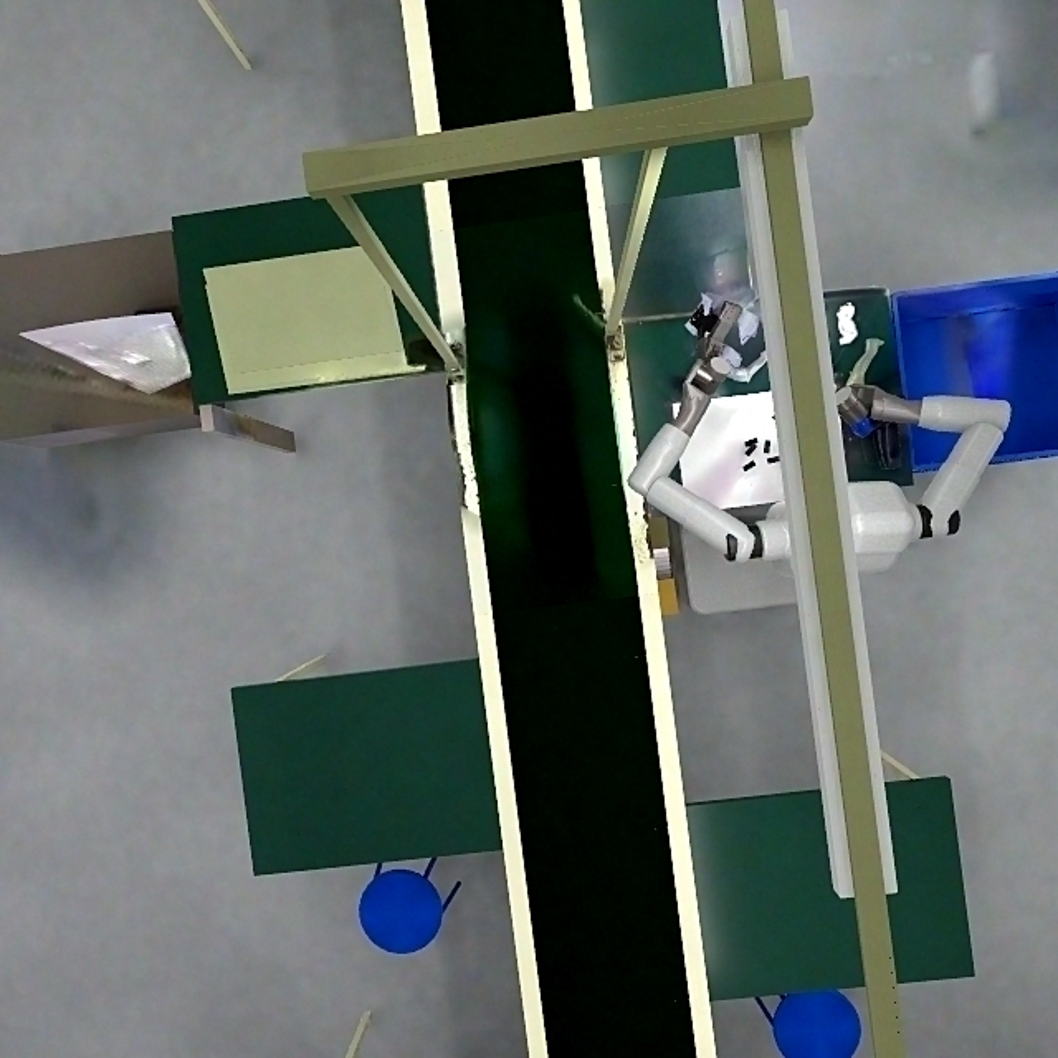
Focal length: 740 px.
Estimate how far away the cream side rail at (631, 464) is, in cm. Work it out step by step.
Physical size ≈ 72.7 cm
Endpoints: (618, 360), (648, 595)
Apparent size = √((648 − 618)² + (595 − 360)²) = 237 px
Depth = focal length × physical size / apparent size = 740 × 72.7 / 237 = 227.0 cm
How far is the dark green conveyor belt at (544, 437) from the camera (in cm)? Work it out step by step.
Physical size ≈ 119.8 cm
Endpoints: (515, 219), (566, 603)
Apparent size = √((566 − 515)² + (603 − 219)²) = 387 px
Depth = focal length × physical size / apparent size = 740 × 119.8 / 387 = 229.1 cm
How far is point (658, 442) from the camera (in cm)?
191.6
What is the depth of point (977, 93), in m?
2.938
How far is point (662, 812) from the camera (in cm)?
227.3
